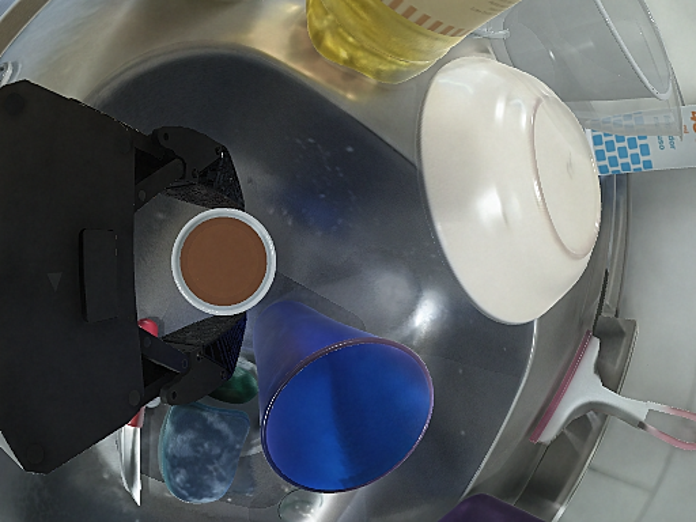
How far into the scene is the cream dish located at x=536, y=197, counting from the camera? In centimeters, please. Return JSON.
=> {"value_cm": 14.1}
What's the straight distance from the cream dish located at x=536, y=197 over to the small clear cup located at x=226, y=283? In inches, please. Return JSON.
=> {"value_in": 7.4}
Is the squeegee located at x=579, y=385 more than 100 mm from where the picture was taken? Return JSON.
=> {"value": true}
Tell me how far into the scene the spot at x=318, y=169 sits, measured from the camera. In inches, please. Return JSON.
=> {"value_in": 7.6}
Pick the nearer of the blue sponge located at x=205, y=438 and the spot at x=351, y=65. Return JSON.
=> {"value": "spot at x=351, y=65"}
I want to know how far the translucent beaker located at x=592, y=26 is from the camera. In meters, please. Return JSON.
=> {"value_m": 0.099}
